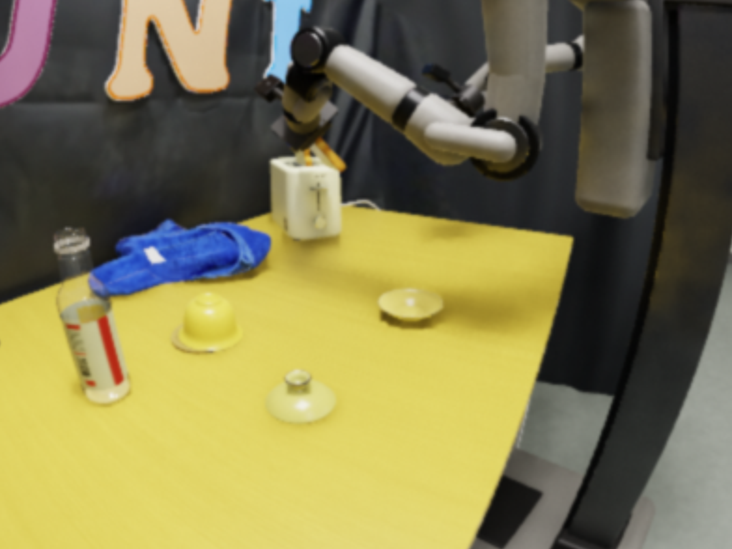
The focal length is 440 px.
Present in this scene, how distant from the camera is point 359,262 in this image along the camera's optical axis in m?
0.86

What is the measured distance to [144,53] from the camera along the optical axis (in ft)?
2.11

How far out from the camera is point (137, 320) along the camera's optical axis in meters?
0.61

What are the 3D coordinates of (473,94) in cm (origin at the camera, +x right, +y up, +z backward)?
(20.8, 34.3, -77.8)

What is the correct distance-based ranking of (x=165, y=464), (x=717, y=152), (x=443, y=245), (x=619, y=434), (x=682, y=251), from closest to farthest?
(x=165, y=464) < (x=717, y=152) < (x=682, y=251) < (x=619, y=434) < (x=443, y=245)

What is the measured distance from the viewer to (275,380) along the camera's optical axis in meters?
0.50

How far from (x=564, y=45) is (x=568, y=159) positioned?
631 millimetres

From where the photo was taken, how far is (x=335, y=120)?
130.9 cm

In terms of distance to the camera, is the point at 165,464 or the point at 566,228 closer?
the point at 165,464

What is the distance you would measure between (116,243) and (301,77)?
526 mm

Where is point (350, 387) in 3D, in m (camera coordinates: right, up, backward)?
(-0.018, -0.129, -0.489)

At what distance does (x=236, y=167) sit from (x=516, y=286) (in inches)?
27.94

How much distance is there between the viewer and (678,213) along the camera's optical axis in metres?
0.46

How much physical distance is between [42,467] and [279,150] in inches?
38.85

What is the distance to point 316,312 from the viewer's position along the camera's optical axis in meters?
0.66

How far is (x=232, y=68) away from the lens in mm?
914

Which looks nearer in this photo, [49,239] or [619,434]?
[619,434]
